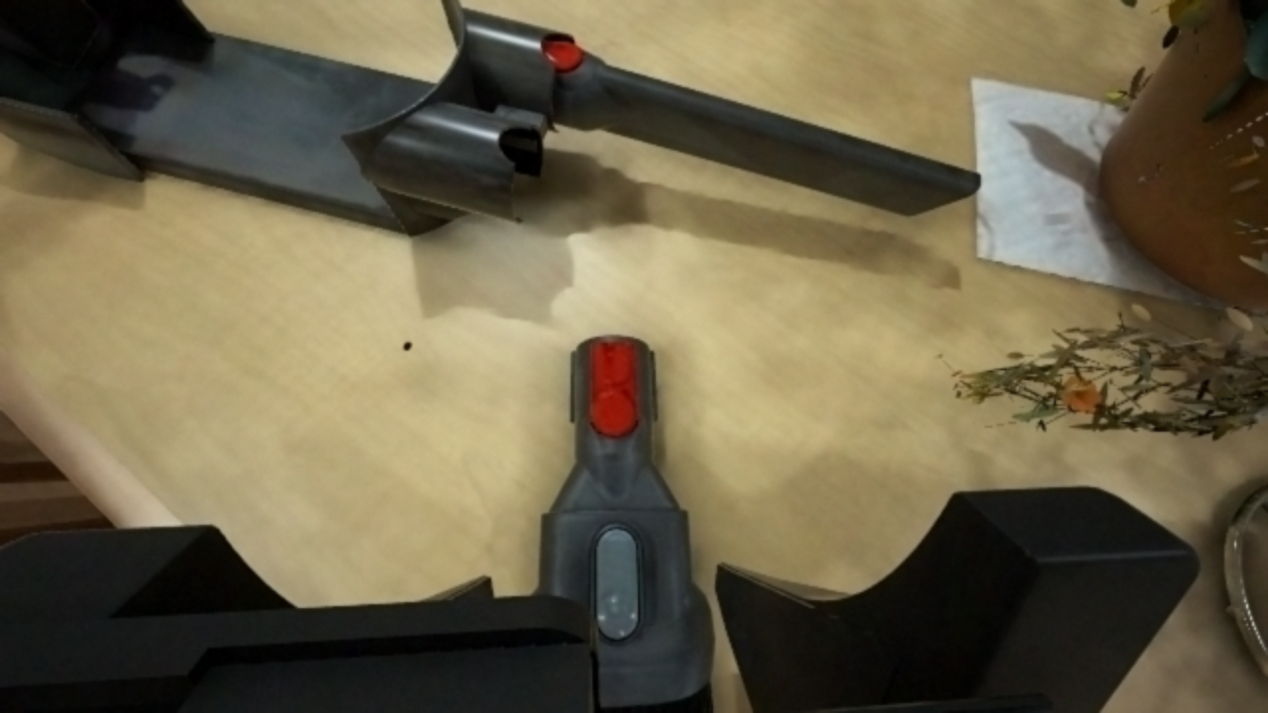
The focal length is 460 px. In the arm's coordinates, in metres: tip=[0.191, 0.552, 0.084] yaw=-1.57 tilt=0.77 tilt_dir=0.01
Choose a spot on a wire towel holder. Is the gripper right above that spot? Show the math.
Wire towel holder: at (1239, 611)
Going straight down, the gripper lands at: (606, 574)
Error right in the picture ≈ 0.277 m
Error up in the picture ≈ -0.032 m
Picture right, in the arm's axes = (cos(yaw), sin(yaw)) = (cos(-1.57), sin(-1.57)) = (0.001, -1.000)
Picture up, in the arm's axes = (-sin(yaw), cos(yaw)) = (1.000, 0.001)
Move = error right × picture right + error up × picture up = 0.277 × (0.001, -1.000) + (-0.032) × (1.000, 0.001) = (-0.032, -0.277) m
New position = tip + move = (0.191, 0.552) + (-0.032, -0.277) = (0.159, 0.275) m
Length of the move = √((-0.032)² + (-0.277)²) = 0.279 m
Lined up (within 0.02 m)? 0.279 ≥ 0.02, so no
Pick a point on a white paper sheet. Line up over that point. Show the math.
White paper sheet: at (1047, 139)
Going straight down, the gripper lands at: (606, 574)
Error right in the picture ≈ 0.286 m
Error up in the picture ≈ 0.235 m
Picture right, in the arm's axes = (cos(yaw), sin(yaw)) = (cos(-1.57), sin(-1.57)) = (0.001, -1.000)
Picture up, in the arm's axes = (-sin(yaw), cos(yaw)) = (1.000, 0.001)
Move = error right × picture right + error up × picture up = 0.286 × (0.001, -1.000) + 0.235 × (1.000, 0.001) = (0.235, -0.286) m
New position = tip + move = (0.191, 0.552) + (0.235, -0.286) = (0.426, 0.266) m
Length of the move = √(0.235² + (-0.286)²) = 0.370 m
Lined up to begin with (within 0.02 m)? 0.370 ≥ 0.02, so no
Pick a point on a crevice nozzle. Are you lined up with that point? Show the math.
Crevice nozzle: at (910, 189)
Going straight down, the gripper lands at: (606, 574)
Error right in the picture ≈ 0.156 m
Error up in the picture ≈ 0.168 m
Picture right, in the arm's axes = (cos(yaw), sin(yaw)) = (cos(-1.57), sin(-1.57)) = (0.001, -1.000)
Picture up, in the arm's axes = (-sin(yaw), cos(yaw)) = (1.000, 0.001)
Move = error right × picture right + error up × picture up = 0.156 × (0.001, -1.000) + 0.168 × (1.000, 0.001) = (0.168, -0.156) m
New position = tip + move = (0.191, 0.552) + (0.168, -0.156) = (0.359, 0.396) m
Length of the move = √(0.168² + (-0.156)²) = 0.229 m
Lined up (within 0.02 m)? 0.229 ≥ 0.02, so no
